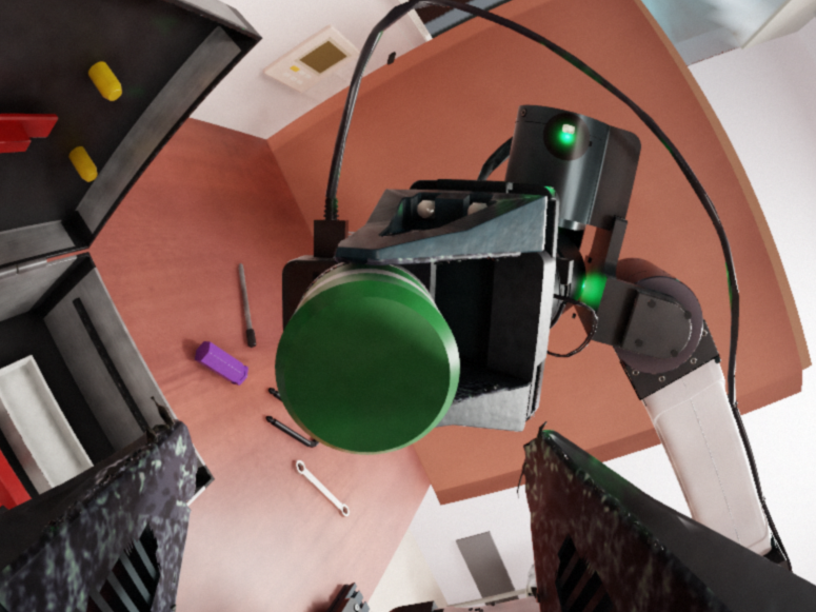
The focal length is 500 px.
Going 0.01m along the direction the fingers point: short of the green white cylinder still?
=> yep
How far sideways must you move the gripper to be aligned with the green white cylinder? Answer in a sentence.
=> The side-to-side move that centers the gripper on the green white cylinder is 0.006m right.
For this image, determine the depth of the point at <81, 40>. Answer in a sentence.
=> The camera's distance to the point at <81, 40> comes out to 0.147m.
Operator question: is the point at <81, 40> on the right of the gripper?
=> nope
